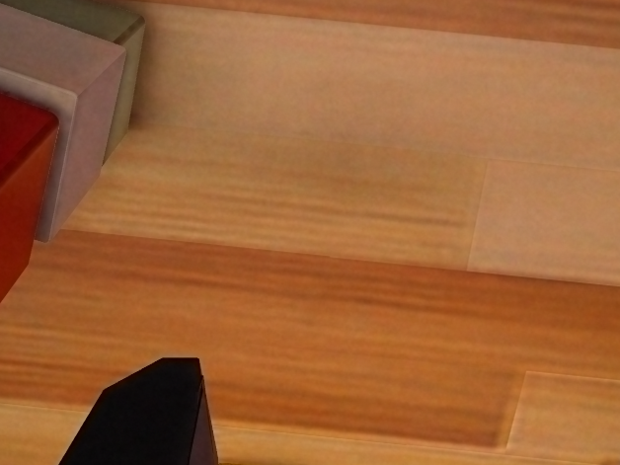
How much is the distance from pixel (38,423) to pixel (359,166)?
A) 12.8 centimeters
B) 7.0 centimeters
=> A)
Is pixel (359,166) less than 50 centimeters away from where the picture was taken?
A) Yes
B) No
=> A)
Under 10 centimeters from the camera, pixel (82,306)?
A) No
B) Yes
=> A)
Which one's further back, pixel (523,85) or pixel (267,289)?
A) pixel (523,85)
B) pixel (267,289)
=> B)
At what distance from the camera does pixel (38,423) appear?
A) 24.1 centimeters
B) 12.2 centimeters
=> A)
